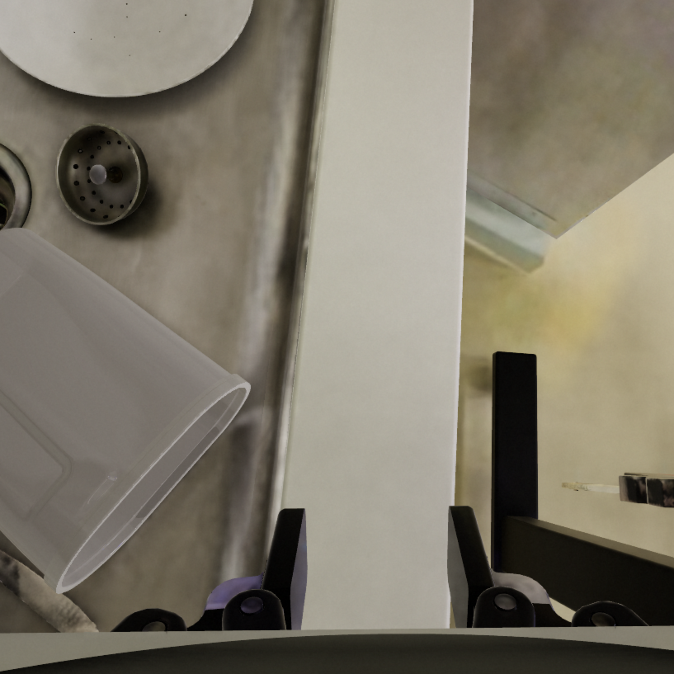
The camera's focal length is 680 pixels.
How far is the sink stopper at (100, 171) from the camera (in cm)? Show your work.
Physical size ~ 8.1 cm
Edge pixels: (78, 127), (123, 218)
Size in pixels = sqrt((123 - 78)**2 + (218 - 127)**2) = 102 px
Distance = focal length * physical size / size in pixels = 680 * 8.1 / 102 = 54.0 cm
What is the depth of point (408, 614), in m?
0.382
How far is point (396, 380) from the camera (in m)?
0.416
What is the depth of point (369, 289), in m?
0.429
